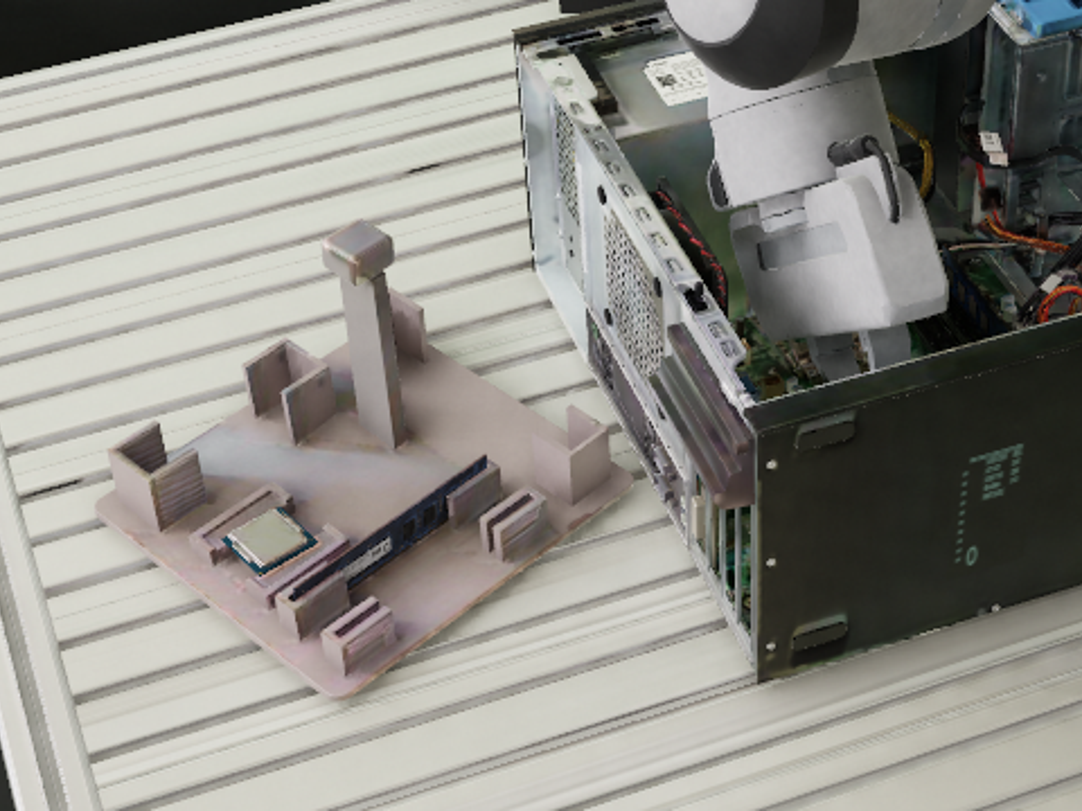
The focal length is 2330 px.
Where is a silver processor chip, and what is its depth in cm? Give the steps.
Pixel: (267, 546)
Opposite edges: (239, 558), (299, 523)
Span in the image = sqrt((299 - 239)^2 + (558 - 523)^2) = 69 px
True span ≈ 3.7 cm
Depth = focal length * true span / span in the image = 2330 * 3.7 / 69 = 124.9 cm
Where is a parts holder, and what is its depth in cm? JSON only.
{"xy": [303, 431], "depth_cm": 130.3}
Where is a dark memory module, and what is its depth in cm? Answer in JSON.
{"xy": [404, 537], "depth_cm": 122.9}
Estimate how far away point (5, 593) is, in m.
1.256
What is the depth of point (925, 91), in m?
1.438
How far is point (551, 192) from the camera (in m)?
1.370
